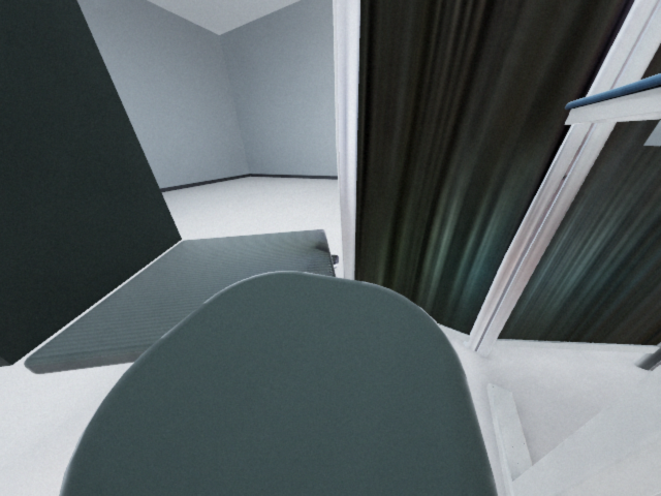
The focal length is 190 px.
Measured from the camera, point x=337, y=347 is 84 millimeters away.
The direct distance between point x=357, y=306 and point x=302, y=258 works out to 372 millimeters.
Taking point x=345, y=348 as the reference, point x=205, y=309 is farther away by 24 millimeters.
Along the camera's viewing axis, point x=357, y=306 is 106 millimeters out.
